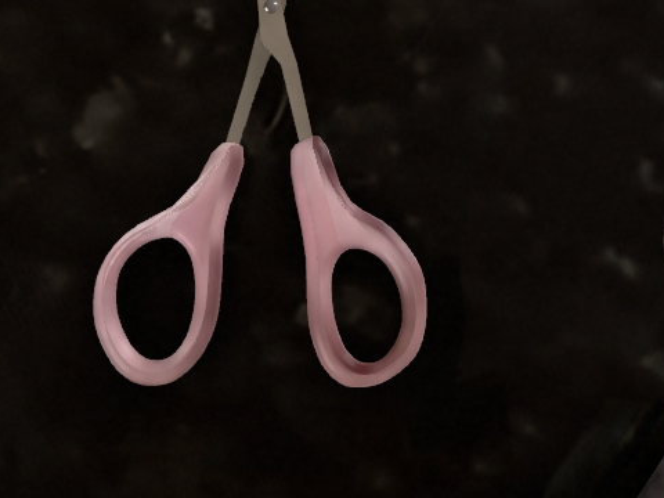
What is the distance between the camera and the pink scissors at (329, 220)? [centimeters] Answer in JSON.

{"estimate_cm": 17.7}

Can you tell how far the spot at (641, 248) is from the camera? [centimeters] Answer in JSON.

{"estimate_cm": 18.5}

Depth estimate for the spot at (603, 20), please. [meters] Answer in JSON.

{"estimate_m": 0.189}

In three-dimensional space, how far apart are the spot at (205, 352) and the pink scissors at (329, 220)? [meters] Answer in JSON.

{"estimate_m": 0.031}

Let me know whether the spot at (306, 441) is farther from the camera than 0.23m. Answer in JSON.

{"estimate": false}

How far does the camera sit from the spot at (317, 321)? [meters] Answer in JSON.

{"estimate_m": 0.176}

